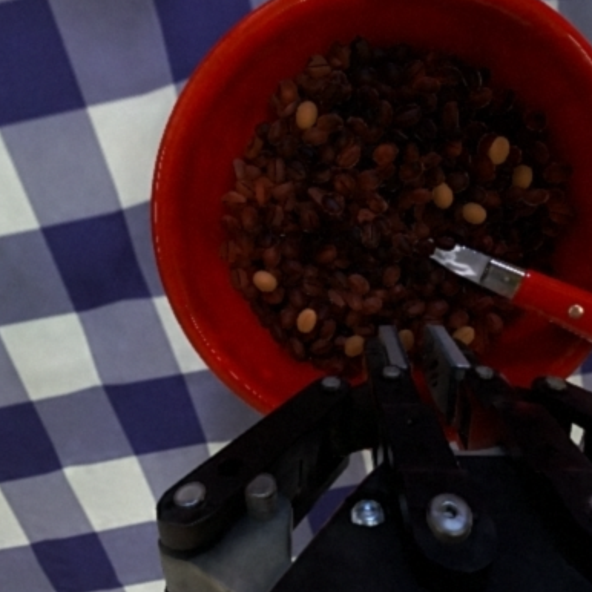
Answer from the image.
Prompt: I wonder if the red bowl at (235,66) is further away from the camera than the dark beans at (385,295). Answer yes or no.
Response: No

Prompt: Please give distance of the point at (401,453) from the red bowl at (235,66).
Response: Just about 11.5 cm.

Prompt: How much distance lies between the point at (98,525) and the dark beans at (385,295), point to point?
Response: I'd say 21.9 cm.

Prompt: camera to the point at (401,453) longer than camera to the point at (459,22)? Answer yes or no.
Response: No

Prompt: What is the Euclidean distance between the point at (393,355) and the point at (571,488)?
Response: The distance is about 7.0 cm.

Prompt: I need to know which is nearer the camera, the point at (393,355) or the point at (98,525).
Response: Should be the point at (393,355).

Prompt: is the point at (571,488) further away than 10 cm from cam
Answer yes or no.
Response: No

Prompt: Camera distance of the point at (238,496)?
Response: The depth is 8.1 cm.

